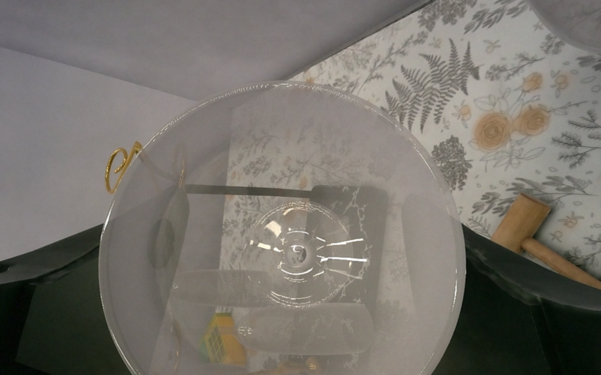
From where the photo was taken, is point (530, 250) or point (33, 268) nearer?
point (33, 268)

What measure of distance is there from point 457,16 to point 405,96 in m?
0.107

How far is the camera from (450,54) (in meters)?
0.502

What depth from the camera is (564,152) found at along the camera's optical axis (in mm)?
385

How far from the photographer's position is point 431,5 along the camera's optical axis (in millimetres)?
536

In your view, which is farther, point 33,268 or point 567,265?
point 567,265

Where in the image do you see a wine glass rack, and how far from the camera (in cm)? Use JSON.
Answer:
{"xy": [138, 147], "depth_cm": 41.8}

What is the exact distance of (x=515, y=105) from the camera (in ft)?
1.407

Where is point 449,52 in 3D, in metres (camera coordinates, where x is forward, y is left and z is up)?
(0.503, -0.172, 0.156)

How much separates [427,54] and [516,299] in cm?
50.3

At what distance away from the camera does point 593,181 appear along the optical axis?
0.363 m

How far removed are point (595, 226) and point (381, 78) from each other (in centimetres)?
32.1

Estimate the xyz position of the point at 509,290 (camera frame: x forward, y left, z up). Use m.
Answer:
(0.080, -0.038, -0.019)

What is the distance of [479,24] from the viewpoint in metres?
0.476

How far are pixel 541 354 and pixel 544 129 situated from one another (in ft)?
1.283

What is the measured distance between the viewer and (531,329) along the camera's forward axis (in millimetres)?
71

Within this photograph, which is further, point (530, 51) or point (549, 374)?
point (530, 51)

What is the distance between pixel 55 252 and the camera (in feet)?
0.293
